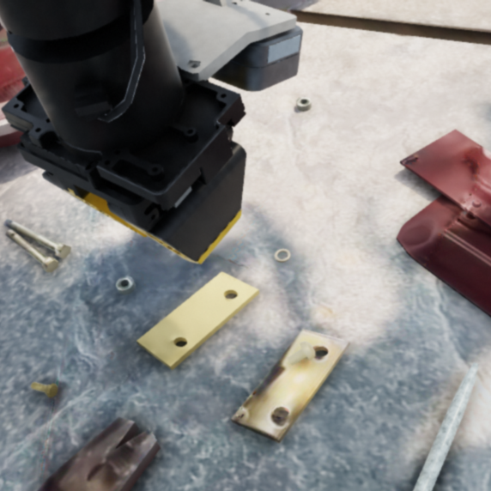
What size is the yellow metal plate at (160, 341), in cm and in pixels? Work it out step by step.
Actual size ≈ 6.5 cm
Opposite edges: (153, 356), (239, 280)
Size in pixels = √((239 - 153)² + (356 - 280)²) = 115 px
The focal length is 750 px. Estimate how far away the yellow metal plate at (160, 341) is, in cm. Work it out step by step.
Depth = focal length × actual size / size in pixels = 750 × 6.5 / 115 = 42.4 cm
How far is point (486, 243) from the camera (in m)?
0.430
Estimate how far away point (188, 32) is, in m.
0.330
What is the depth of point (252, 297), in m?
0.428
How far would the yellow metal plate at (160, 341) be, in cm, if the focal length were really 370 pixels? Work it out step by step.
Depth = focal length × actual size / size in pixels = 370 × 6.5 / 115 = 20.9 cm
